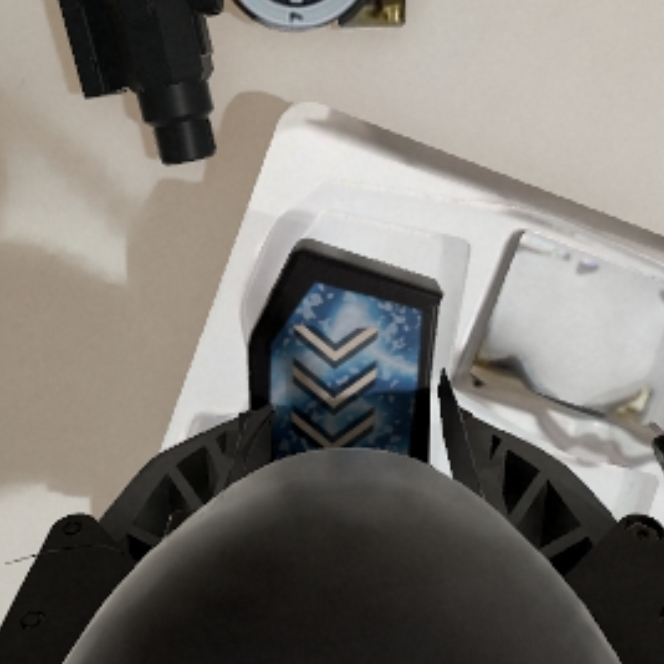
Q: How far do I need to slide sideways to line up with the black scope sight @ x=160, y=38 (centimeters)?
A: From here, 5.7 centimeters left.
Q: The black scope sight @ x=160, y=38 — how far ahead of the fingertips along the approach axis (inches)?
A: Still 2.6 inches.
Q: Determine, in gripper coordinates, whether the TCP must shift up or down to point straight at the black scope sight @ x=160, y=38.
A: It's up.
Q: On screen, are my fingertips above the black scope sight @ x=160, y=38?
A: No.
